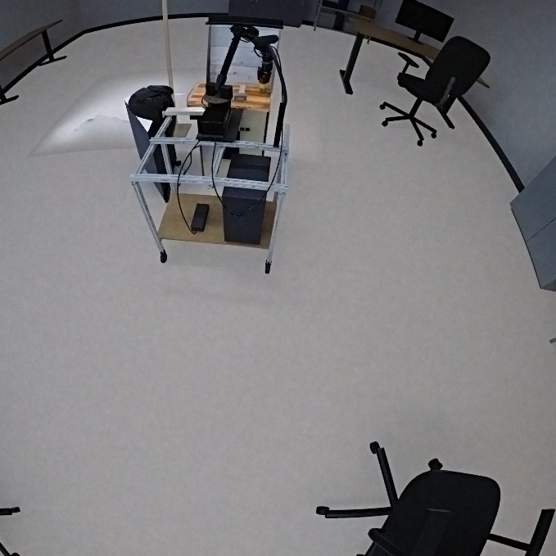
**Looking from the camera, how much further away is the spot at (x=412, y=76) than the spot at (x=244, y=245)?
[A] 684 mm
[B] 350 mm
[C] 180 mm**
[A] 684 mm

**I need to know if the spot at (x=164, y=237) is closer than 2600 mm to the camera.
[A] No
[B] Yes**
[B] Yes

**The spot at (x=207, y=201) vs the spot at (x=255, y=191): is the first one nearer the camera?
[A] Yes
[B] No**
[B] No

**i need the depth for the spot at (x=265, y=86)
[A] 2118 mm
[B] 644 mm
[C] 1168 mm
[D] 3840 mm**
[C] 1168 mm

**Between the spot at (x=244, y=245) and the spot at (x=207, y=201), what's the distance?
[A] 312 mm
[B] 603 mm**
[A] 312 mm

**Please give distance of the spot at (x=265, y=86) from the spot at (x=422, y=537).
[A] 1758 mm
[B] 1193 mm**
[A] 1758 mm

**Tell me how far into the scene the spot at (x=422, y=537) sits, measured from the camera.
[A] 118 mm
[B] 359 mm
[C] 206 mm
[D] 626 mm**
[B] 359 mm

